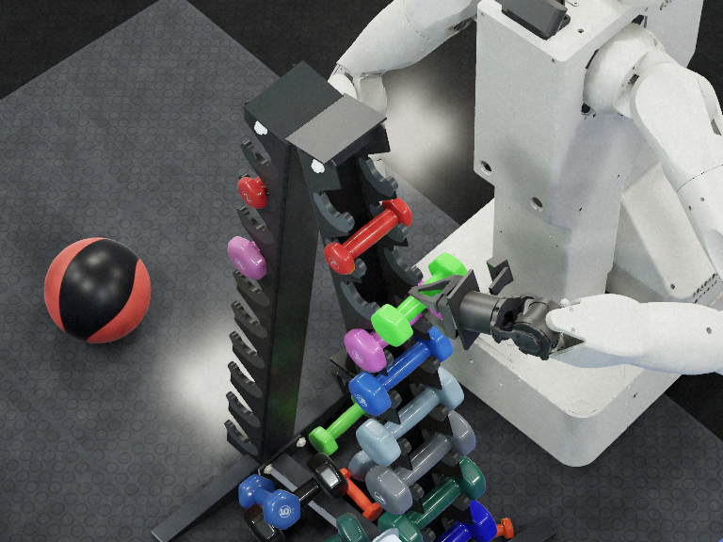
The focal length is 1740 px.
viewer distance to the black dumbbell rack at (318, 151) (feet) = 7.9
estimated depth of point (652, 463) (feet) = 11.6
the green dumbbell at (389, 319) depth estimate (feet) = 8.2
depth at the light grey hex dumbbell at (378, 436) (feet) = 9.2
the purple dumbbell at (241, 251) camera depth (feet) = 9.1
the red dumbbell at (402, 213)/point (102, 424) farther from lens = point (102, 424)
point (324, 172) depth from viewpoint (feet) = 8.0
